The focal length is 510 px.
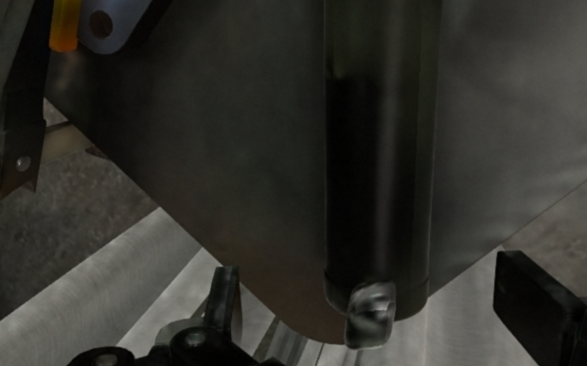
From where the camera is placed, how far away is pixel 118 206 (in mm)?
1404

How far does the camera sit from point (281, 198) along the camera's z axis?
0.225m

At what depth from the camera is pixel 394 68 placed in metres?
0.159

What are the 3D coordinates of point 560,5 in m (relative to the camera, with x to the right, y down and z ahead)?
(0.090, -0.060, 0.177)

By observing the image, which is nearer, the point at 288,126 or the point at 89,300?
the point at 288,126

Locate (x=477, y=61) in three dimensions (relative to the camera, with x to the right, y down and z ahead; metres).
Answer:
(0.067, -0.044, 0.188)

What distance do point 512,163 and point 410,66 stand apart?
0.217 ft

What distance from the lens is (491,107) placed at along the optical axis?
0.630 ft

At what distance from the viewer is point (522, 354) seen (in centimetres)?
75.5

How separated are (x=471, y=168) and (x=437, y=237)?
0.106ft

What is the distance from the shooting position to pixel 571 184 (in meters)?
0.194

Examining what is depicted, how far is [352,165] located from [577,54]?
0.088 meters

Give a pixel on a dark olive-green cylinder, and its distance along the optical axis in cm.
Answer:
(399, 123), 16.4 cm

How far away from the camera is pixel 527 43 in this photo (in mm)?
183

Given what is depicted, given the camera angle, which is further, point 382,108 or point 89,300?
point 89,300

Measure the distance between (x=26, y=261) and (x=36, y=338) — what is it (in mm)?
1238

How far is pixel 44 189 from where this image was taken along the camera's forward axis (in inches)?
57.14
